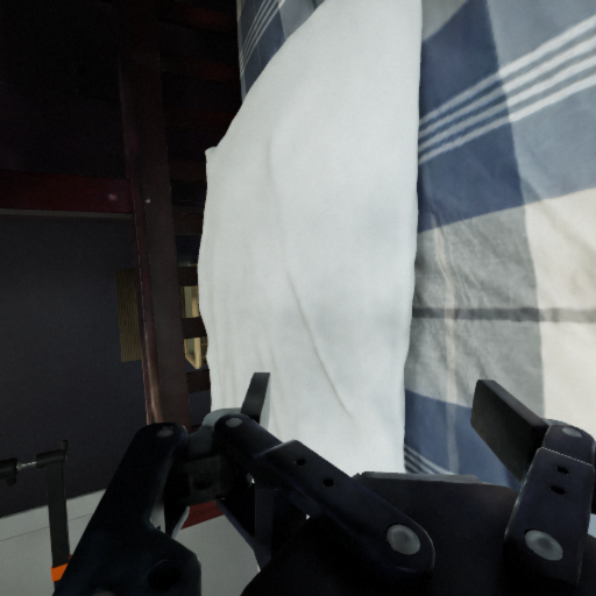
1. Of pixel (529,33) and pixel (403,554), is the latter farther from the camera?
no
2. Under 39 centimetres from the camera, pixel (523,114)?
yes
3. Please report the distance between the lens and pixel (64,8). Roughly is fine.
137 centimetres.
4. From where this photo was taken, how far away is pixel (298,263)? Roughly is fine.
Approximately 34 centimetres.
5. How far is pixel (391,435) from me, looking through this camera? Roughly is fine.
It's about 34 centimetres away.
6. Estimate the camera's range to pixel (427,295). Roughly is fine.
35 centimetres.
7. Measure the straight-line distance from pixel (403,554) to pixel (529,33). Roughly is fine.
31 centimetres
